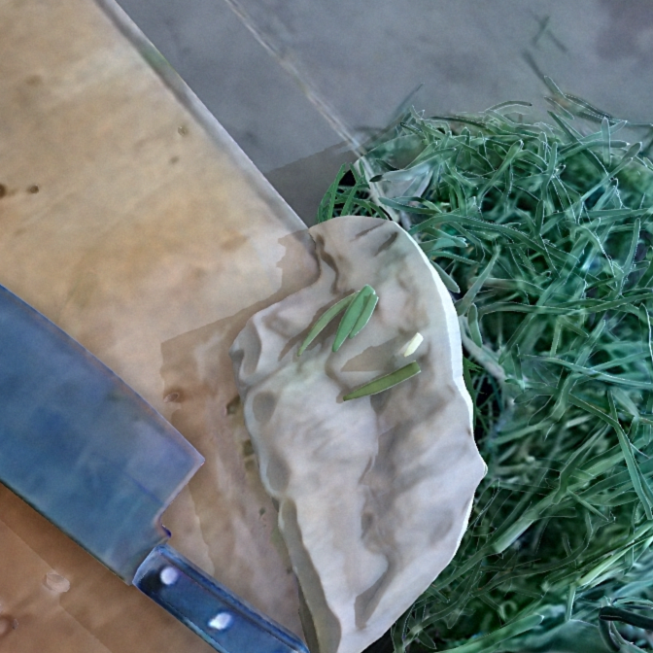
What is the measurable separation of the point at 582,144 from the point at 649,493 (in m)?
0.35

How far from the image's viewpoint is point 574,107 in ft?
2.88

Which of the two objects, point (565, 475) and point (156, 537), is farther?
point (565, 475)

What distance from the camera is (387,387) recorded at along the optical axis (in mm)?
304

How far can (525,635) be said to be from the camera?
49.8 centimetres

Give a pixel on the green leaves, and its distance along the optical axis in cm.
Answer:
[613, 380], 46.7 cm

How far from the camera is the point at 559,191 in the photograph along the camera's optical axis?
21.41 inches

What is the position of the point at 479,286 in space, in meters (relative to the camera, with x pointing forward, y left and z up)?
(0.490, -0.133, 0.036)

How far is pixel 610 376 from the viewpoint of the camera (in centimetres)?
46.7

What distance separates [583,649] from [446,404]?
301 millimetres

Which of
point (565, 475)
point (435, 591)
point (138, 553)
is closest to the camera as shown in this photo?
point (138, 553)

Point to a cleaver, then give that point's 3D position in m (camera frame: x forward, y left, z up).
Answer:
[20, 396], at (0.264, 0.145, -0.033)

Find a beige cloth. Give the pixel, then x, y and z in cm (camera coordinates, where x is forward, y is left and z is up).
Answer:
[318,418], at (28.9, 0.4, -4.6)

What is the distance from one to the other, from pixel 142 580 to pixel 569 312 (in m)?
0.39

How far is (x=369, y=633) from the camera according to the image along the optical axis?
29.2cm

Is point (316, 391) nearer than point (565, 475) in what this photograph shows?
Yes

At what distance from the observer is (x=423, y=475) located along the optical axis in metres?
0.30

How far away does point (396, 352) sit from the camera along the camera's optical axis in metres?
0.29

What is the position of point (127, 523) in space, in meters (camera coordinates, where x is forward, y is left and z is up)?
(0.267, 0.094, -0.092)

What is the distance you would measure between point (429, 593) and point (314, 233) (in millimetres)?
334
